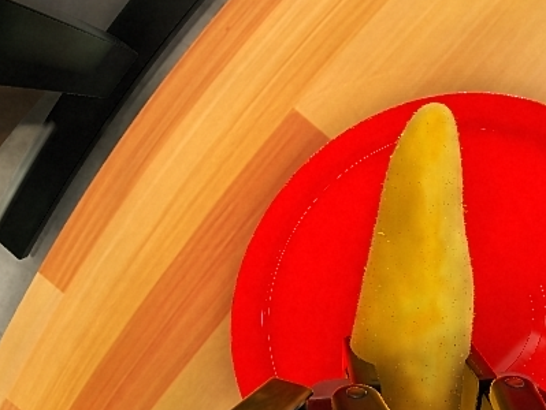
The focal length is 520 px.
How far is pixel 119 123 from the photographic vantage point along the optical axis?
76.8 centimetres

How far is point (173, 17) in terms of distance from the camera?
708 millimetres

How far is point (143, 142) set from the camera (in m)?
0.20

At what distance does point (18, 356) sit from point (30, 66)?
0.35 m

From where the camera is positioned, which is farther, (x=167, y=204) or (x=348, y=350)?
(x=167, y=204)

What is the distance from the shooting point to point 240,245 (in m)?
0.20

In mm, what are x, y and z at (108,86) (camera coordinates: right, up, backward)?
(-231, 170, -702)

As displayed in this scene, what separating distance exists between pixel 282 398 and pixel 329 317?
0.308ft

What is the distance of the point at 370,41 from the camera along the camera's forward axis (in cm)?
18.6

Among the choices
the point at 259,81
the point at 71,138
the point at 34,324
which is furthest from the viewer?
the point at 71,138

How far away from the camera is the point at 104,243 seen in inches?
8.05

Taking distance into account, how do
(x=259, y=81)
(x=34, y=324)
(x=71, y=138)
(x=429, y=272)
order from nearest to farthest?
(x=429, y=272) < (x=259, y=81) < (x=34, y=324) < (x=71, y=138)

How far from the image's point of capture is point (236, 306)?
7.20 inches

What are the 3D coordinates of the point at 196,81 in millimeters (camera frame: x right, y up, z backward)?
(-29, 47, -193)

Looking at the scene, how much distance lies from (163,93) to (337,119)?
66mm

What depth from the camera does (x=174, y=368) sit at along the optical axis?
0.690 feet

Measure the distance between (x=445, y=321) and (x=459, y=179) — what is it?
0.04 m

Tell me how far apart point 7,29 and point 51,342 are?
11.99 inches

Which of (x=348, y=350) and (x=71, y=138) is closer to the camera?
(x=348, y=350)

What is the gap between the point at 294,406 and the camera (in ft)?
0.34

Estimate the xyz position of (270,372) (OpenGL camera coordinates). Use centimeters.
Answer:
(-0.2, -6.7, -20.3)

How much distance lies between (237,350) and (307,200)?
6.1 cm

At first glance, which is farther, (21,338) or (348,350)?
(21,338)
